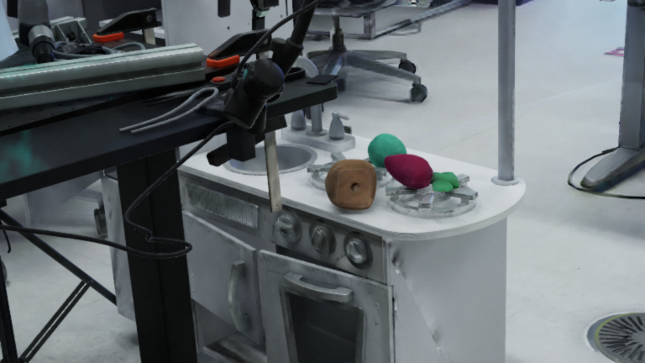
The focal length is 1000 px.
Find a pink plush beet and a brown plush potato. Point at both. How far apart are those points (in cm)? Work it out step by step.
Pink plush beet: at (411, 164), depth ≈ 147.6 cm
Brown plush potato: at (357, 189), depth ≈ 147.1 cm
Difference in the image plane ≈ 8.8 cm
Depth difference = 147.6 − 147.1 = 0.5 cm
Straight-line distance = √(difference in the image plane² + depth difference²) = √(8.8² + 0.5²) = 8.8 cm
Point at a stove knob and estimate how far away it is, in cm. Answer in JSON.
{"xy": [285, 228], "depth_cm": 155.8}
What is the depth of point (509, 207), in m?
1.468
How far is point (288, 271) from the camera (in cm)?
156.7
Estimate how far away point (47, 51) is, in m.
1.204
